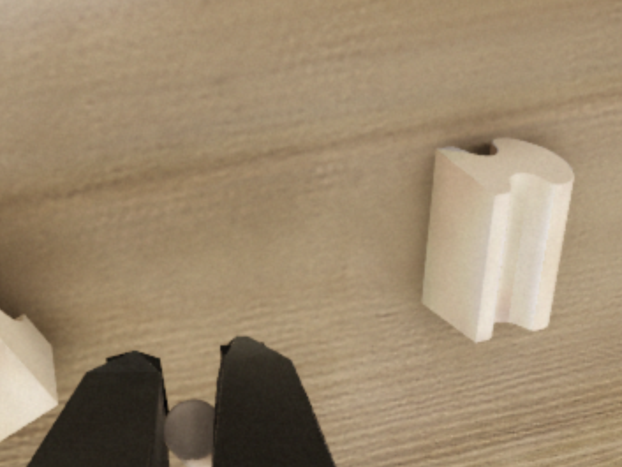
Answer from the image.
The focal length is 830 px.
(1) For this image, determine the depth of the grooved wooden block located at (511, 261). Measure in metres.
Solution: approx. 0.247 m
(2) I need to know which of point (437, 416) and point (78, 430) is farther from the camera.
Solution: point (437, 416)
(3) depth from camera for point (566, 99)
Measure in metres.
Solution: approx. 0.261 m
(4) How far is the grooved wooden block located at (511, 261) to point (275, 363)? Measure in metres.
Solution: approx. 0.142 m
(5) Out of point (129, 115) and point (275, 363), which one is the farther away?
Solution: point (129, 115)
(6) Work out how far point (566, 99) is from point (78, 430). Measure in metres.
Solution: approx. 0.199 m
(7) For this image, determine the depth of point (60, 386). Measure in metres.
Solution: approx. 0.242 m
